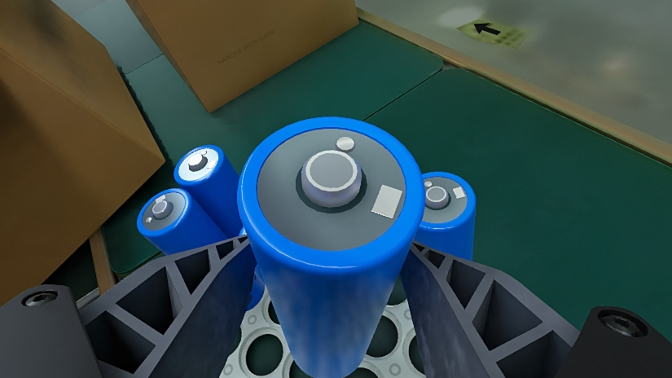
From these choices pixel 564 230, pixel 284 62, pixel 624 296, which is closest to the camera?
pixel 624 296

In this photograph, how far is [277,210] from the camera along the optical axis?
0.076 m

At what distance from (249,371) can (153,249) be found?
0.201 m

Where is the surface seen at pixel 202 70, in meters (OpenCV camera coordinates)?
(-0.192, -0.170, 0.538)

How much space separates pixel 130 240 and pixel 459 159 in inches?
15.41

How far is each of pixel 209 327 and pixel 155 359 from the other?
0.019m

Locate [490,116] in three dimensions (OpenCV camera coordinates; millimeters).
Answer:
(175, -82, 435)

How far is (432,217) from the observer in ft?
0.658

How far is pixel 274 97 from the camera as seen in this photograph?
56.6 centimetres

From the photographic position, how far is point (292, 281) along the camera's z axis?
77 millimetres

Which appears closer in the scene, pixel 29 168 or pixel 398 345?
pixel 398 345

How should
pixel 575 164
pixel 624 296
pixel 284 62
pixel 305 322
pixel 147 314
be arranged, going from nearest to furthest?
1. pixel 147 314
2. pixel 305 322
3. pixel 624 296
4. pixel 575 164
5. pixel 284 62

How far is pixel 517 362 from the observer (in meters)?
0.061

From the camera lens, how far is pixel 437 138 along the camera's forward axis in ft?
1.426

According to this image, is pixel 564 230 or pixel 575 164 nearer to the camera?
pixel 564 230

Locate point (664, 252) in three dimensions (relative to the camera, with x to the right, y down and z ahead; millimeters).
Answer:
(254, 50, 304)

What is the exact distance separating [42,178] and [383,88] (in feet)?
1.357

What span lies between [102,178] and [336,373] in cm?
39.0

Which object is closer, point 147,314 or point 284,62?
point 147,314

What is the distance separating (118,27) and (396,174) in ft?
3.537

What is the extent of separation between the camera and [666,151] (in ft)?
1.174

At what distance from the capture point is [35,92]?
35.0 cm

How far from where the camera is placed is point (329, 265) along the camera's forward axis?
0.069m
